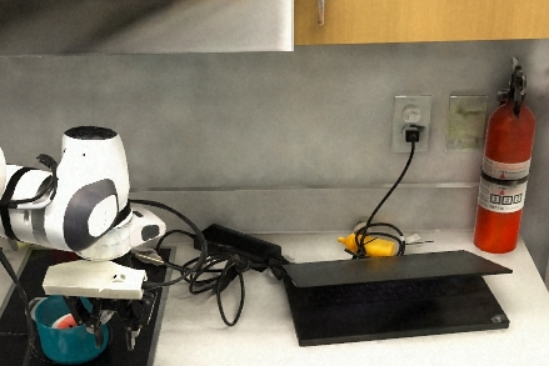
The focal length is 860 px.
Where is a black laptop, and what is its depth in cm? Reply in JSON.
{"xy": [322, 292], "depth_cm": 154.8}
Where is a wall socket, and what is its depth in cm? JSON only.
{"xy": [412, 111], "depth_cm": 162.6}
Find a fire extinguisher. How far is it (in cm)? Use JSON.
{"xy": [500, 195], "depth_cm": 159.6}
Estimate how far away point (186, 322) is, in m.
1.512
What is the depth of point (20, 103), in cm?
165.6
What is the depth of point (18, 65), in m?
1.616
